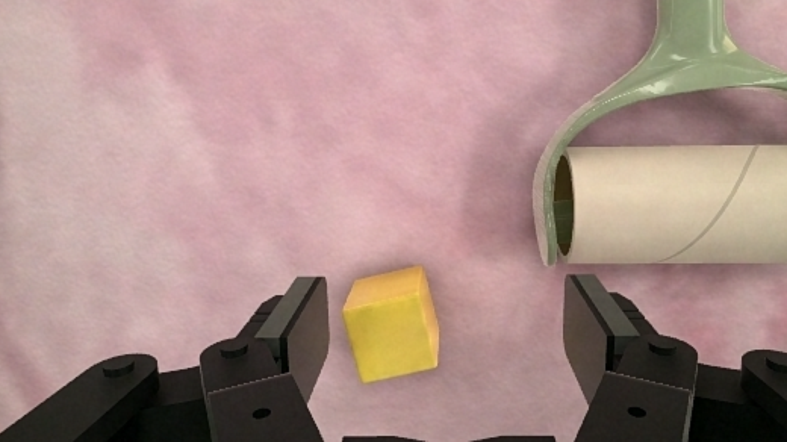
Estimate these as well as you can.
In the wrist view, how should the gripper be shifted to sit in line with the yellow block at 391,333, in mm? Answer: left: 20 millimeters / down: 39 millimeters
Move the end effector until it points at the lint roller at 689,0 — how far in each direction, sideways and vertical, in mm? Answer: right: 80 millimeters / up: 84 millimeters
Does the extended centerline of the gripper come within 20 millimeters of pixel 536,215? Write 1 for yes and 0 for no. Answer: 0
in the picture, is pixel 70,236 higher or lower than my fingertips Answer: higher
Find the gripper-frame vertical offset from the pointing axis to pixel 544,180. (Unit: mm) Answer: up: 21 millimeters
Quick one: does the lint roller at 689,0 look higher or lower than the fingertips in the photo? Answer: higher
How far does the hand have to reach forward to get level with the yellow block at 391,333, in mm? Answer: approximately 66 millimeters
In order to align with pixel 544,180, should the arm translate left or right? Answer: right
